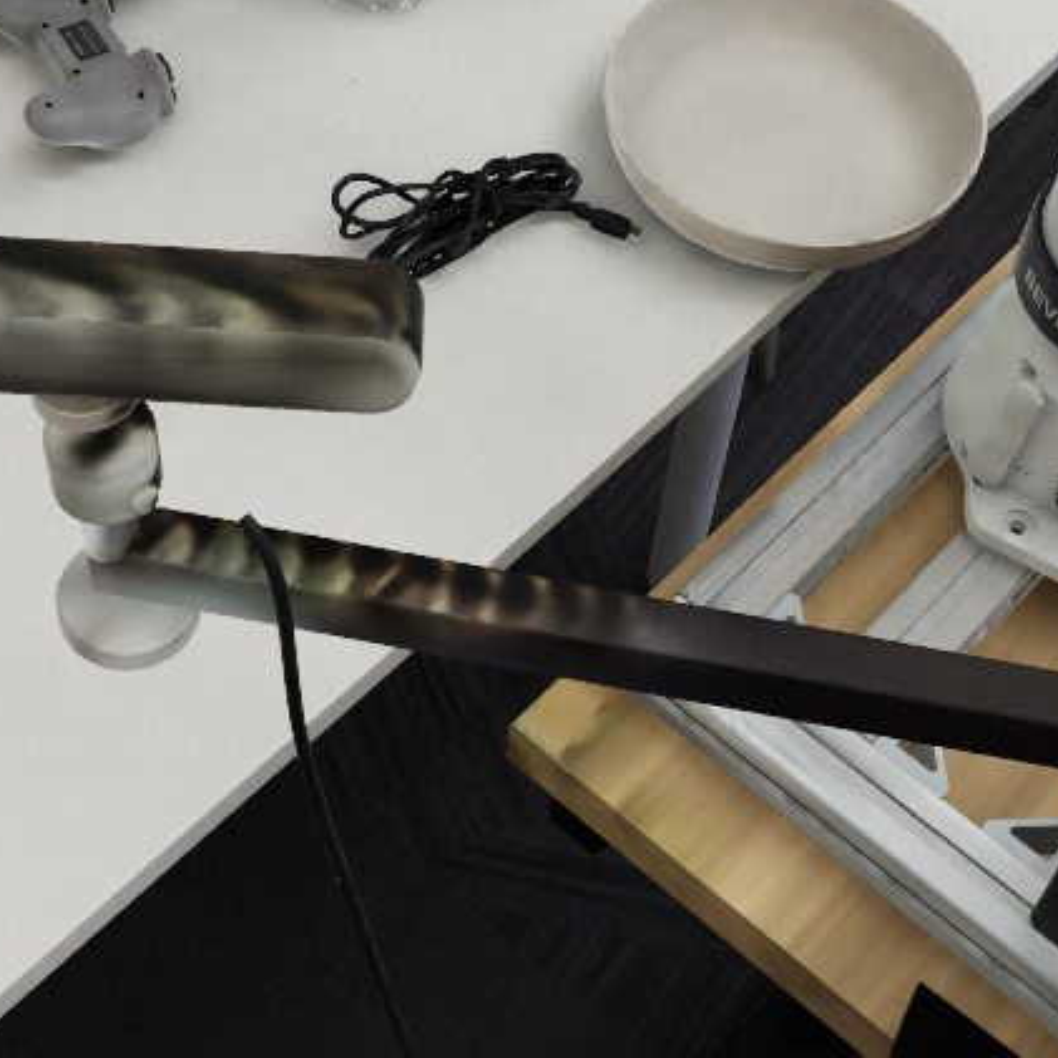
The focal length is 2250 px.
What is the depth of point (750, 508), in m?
1.109
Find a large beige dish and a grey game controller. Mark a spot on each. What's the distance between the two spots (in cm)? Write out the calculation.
Large beige dish: at (805, 149), depth ≈ 131.0 cm
Grey game controller: at (66, 114), depth ≈ 121.2 cm
Offset across the image ≈ 40.7 cm
Depth offset = 131.0 − 121.2 = 9.8 cm
Total distance = √(offset across the image² + depth offset²) = √(40.7² + 9.8²) = 41.9 cm
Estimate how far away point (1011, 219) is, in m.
2.285
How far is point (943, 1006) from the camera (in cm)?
94.1
